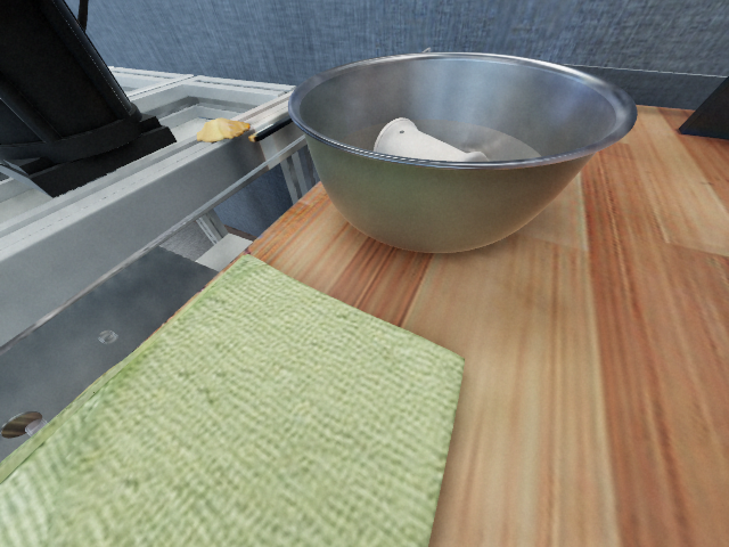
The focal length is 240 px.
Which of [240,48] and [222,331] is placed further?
[240,48]

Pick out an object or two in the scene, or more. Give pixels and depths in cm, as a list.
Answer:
- metal bowl (574,120): 9.7 cm

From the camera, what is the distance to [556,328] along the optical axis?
8.1 centimetres

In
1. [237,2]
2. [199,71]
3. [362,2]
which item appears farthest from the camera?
[199,71]

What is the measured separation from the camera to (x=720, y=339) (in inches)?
3.02

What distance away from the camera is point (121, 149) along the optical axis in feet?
0.559

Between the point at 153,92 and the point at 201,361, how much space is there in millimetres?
400

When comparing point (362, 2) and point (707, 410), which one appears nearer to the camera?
point (707, 410)

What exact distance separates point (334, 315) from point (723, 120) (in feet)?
0.928

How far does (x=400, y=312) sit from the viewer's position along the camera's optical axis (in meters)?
0.087

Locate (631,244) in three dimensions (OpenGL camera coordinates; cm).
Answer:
(11.8, 1.3, -10.4)

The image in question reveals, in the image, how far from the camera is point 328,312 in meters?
0.082

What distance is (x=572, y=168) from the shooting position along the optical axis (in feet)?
0.219

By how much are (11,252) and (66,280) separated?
0.083 ft

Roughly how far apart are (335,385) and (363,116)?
0.142 m

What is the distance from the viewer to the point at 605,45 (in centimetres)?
22.9

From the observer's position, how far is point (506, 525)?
0.173ft

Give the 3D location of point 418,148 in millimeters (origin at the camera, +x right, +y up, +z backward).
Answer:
(25, 57, -107)
